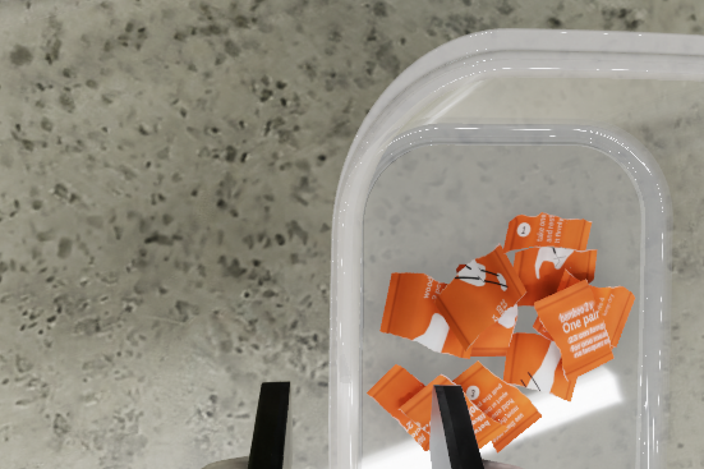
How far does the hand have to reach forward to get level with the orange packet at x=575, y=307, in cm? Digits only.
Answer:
3.7
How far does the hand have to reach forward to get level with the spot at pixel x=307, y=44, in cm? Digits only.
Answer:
6.3
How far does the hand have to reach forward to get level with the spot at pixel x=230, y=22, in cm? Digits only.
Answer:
6.1
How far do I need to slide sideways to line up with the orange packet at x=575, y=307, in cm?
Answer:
right: 6.6
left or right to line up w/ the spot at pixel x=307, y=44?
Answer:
left
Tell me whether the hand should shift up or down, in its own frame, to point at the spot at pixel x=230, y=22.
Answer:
up
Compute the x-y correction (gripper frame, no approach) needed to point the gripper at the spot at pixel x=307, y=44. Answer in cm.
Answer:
left: 1.4, up: 8.5
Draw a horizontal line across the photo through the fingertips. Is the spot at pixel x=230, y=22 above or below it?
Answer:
above
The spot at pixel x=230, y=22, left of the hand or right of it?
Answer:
left
